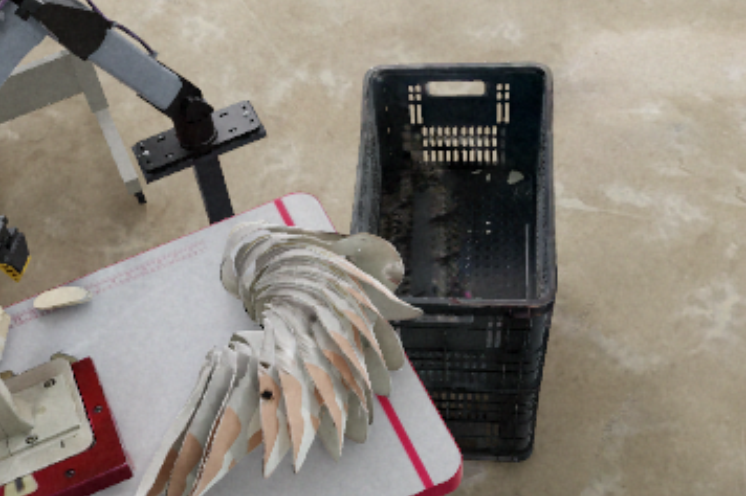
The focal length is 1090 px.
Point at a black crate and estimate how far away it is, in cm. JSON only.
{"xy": [487, 264], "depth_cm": 215.0}
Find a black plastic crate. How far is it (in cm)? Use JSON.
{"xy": [503, 415], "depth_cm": 210.2}
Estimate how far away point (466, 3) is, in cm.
301.6
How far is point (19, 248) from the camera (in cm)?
151.8
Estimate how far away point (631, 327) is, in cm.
237.2
